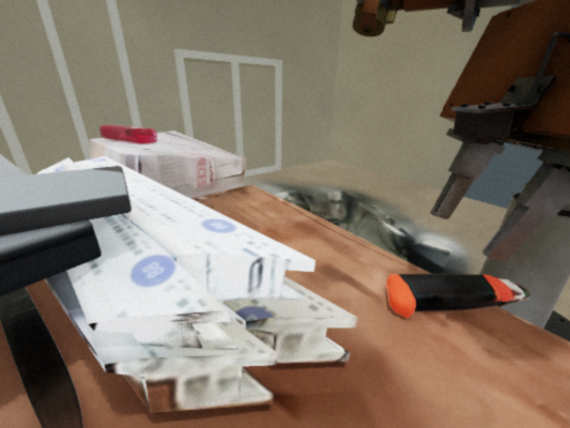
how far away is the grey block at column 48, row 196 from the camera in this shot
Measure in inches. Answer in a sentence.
The camera sees the grey block at column 48, row 196 at a depth of 5.7 in.
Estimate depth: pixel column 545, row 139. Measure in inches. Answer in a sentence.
Pixel column 545, row 139 is at a depth of 6.0 in.
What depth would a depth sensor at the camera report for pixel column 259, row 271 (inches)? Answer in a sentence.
Along the camera's viewing axis, pixel column 259, row 271 is 6.5 in out.
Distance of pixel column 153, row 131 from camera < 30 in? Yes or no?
yes
